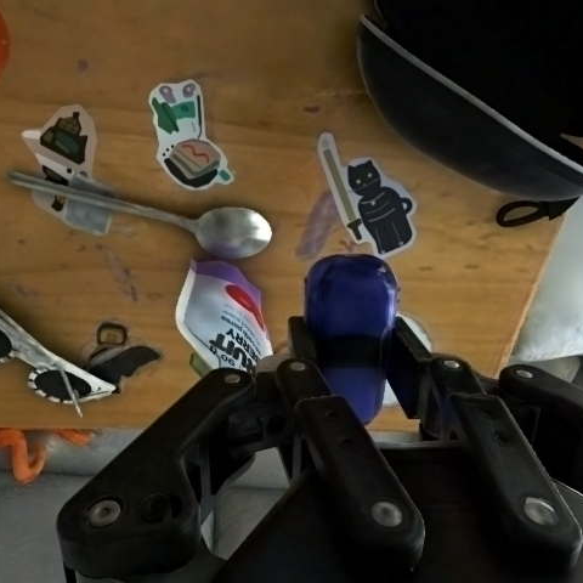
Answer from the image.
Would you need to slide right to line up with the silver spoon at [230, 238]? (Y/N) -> N.
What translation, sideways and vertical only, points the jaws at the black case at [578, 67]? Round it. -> Right 15 centimetres, then up 11 centimetres.
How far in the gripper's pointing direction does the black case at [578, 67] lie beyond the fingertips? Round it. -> 12 centimetres.
